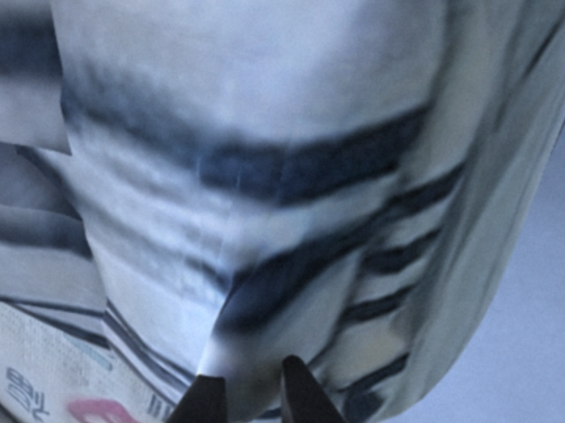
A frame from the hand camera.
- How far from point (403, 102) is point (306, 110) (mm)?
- 14mm.
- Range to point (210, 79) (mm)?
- 91mm.
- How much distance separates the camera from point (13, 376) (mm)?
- 631mm.
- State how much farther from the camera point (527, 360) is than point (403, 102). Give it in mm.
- 220mm.
